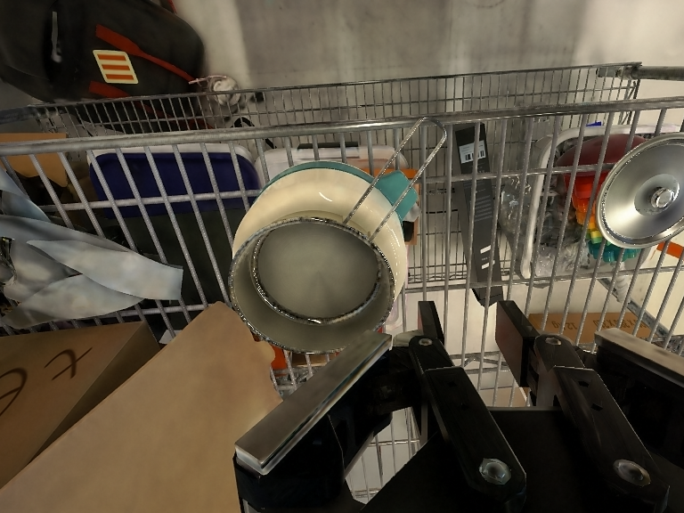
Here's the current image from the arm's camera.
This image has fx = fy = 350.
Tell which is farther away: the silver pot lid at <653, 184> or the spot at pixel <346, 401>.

the silver pot lid at <653, 184>

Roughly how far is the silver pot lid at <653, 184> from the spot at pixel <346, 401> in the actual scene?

30.7 cm

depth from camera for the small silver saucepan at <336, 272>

24.0 cm

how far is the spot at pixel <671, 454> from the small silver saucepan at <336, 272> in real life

18.5 cm

